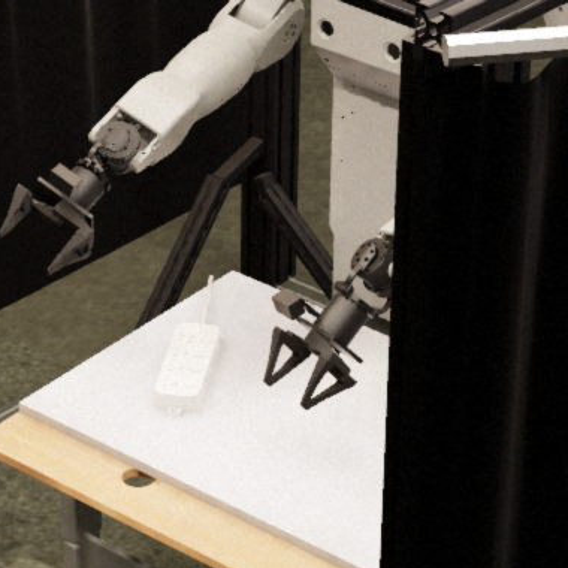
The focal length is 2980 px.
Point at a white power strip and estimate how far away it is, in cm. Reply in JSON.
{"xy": [196, 346], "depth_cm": 448.3}
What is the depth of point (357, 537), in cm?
411.4
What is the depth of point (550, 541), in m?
2.450
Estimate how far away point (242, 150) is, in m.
5.705
